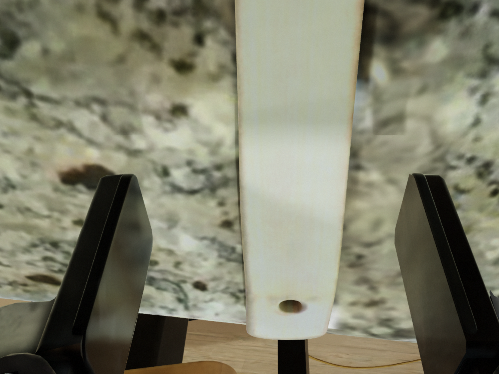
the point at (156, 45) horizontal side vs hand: left
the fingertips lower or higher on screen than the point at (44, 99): lower
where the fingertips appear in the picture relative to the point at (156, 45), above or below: below
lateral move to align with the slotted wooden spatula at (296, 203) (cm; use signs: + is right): 0.6
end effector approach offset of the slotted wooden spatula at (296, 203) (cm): 0.9
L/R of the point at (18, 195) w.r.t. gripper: left
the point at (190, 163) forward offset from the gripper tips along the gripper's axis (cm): 1.7
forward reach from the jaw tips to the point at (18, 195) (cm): 1.7
